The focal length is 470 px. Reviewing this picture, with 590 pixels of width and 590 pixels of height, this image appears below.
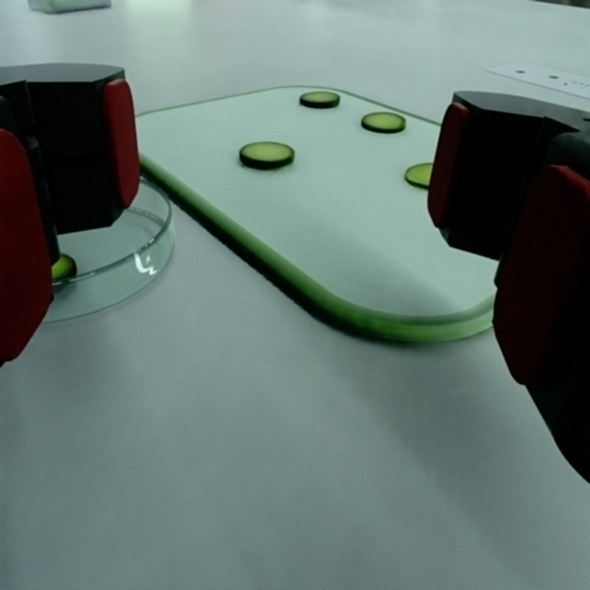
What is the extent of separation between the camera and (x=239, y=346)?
0.560 ft

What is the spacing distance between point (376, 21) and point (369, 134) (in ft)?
1.760

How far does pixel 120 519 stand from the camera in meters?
0.121

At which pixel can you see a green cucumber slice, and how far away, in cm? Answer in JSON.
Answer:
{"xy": [266, 154], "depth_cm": 27.9}

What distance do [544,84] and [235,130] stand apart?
1.079 ft

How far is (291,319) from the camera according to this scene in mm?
183

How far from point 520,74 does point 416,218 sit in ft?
1.198

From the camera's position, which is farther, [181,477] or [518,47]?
[518,47]

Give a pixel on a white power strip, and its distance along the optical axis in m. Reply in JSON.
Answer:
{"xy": [528, 71], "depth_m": 0.503}

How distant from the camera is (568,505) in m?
0.126

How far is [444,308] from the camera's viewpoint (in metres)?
0.180

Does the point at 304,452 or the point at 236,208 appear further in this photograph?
the point at 236,208

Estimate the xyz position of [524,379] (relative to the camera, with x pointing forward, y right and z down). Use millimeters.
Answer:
(77, 37, 14)

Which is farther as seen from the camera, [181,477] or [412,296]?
[412,296]

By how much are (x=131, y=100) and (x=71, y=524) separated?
0.120m

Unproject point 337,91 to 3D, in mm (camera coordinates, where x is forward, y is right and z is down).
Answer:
(410, 37, -177)

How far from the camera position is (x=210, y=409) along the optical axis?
0.488ft

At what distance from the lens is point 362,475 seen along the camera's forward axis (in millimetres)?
132

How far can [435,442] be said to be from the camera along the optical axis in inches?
5.54
